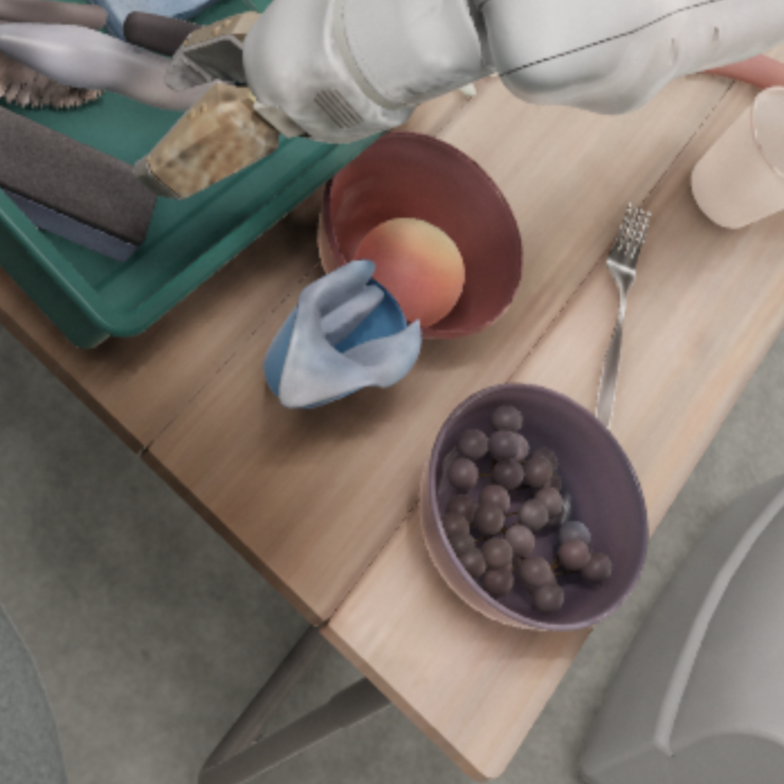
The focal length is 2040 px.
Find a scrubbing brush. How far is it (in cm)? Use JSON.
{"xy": [12, 52], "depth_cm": 124.0}
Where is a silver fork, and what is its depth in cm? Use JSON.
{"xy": [625, 277], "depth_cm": 149.3}
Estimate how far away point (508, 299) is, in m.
1.346
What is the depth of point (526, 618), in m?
1.231
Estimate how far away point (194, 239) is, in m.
1.293
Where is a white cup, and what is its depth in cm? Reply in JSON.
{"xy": [776, 135], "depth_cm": 158.8}
